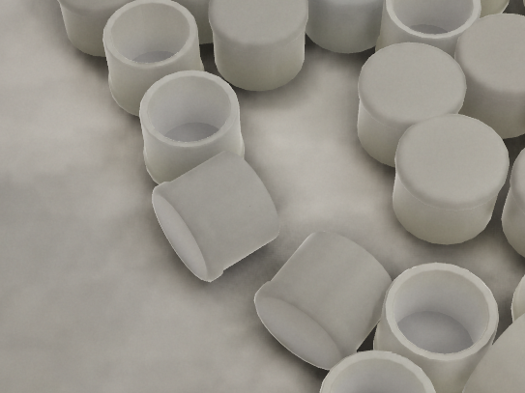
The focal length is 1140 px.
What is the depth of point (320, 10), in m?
0.238
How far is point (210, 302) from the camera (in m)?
0.217
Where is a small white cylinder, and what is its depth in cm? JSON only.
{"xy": [387, 112], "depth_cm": 21.7}
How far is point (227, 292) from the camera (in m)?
0.218
